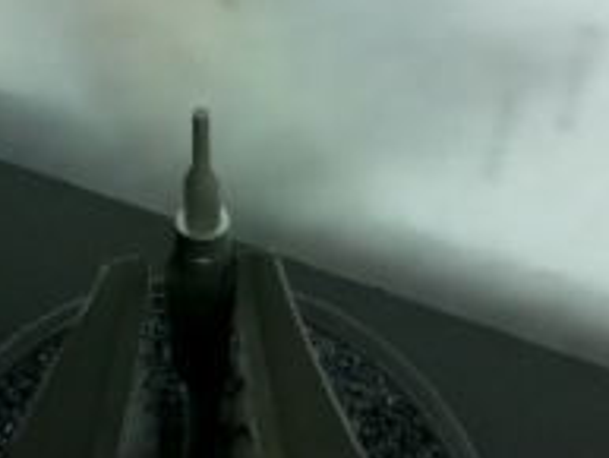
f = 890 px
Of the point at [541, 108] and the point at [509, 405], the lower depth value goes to the point at [541, 108].
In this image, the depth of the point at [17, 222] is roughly 248 millimetres.
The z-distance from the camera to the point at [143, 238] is 250 millimetres.
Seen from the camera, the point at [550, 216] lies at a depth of 248 millimetres.
